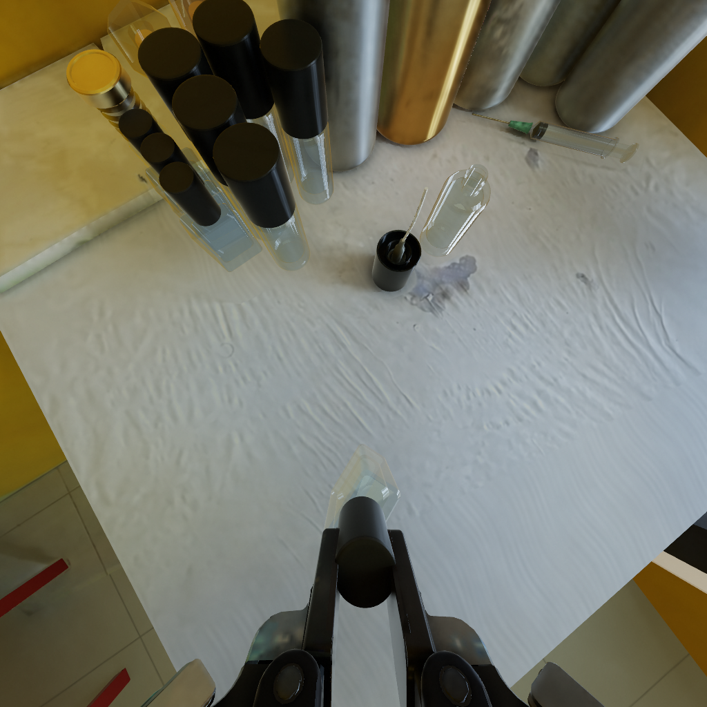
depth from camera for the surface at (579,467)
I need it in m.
Looks like 0.188 m.
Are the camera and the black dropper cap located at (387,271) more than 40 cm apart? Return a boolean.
False
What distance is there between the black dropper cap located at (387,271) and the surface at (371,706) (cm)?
Straight line: 30.6 cm.
